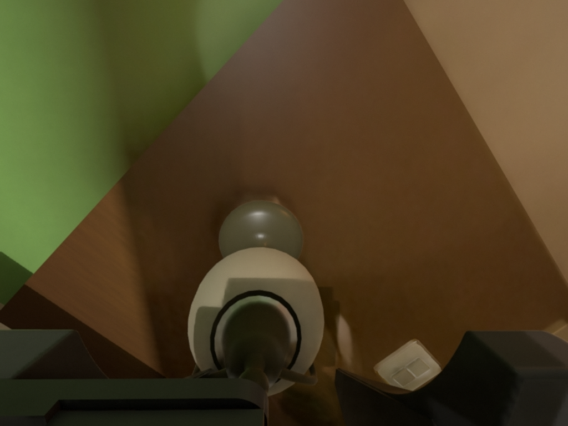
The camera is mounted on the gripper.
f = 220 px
Input: Is the wall switch plate at pixel (x=381, y=368) more distant from the camera than 0.17 meters? Return a boolean.
Output: true
Input: Point (x=193, y=312) farther than point (x=90, y=404) by? Report lengths in metres.
Output: ~0.123 meters
Input: The white wall lamp shade at pixel (x=273, y=324) — depth? Report lengths in metres.
Output: ~0.116 meters
Input: Compute the depth of point (x=243, y=335) in camera coordinates. Report lengths in metres.
Output: ~0.103 meters
Input: Which is closest to the camera between point (x=299, y=288) and point (x=214, y=361)?
Output: point (x=214, y=361)
